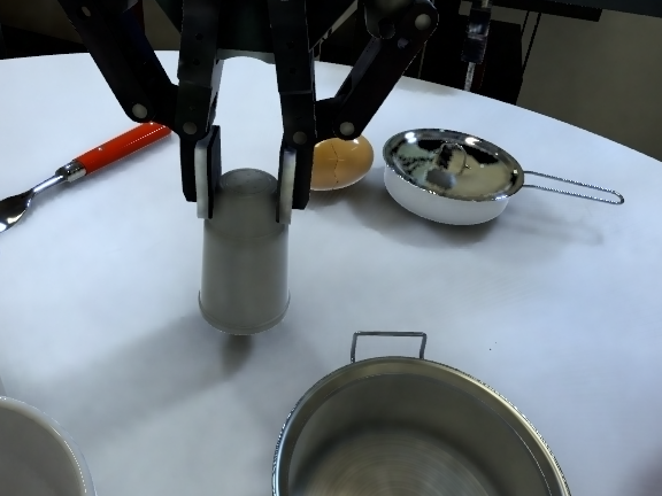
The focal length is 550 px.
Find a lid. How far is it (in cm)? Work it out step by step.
Location: (431, 164)
Endpoints: (385, 148), (523, 182)
Size in the image = sqrt((523 - 385)**2 + (182 - 148)**2) = 142 px
Real size ~ 9.9 cm
Distance from the camera = focal length * real size / size in the image = 550 * 9.9 / 142 = 38.3 cm
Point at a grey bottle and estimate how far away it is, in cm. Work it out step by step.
Location: (240, 284)
Endpoints: (244, 167), (244, 334)
Size in the image = 334 - 167 = 167 px
Real size ~ 7.7 cm
Distance from the camera = focal length * real size / size in the image = 550 * 7.7 / 167 = 25.4 cm
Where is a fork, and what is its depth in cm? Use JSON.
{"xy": [6, 209], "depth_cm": 33.6}
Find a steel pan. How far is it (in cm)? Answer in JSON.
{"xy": [445, 210], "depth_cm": 36.2}
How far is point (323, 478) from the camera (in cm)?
21.8
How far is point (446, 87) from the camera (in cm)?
58.2
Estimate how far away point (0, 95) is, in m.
0.470
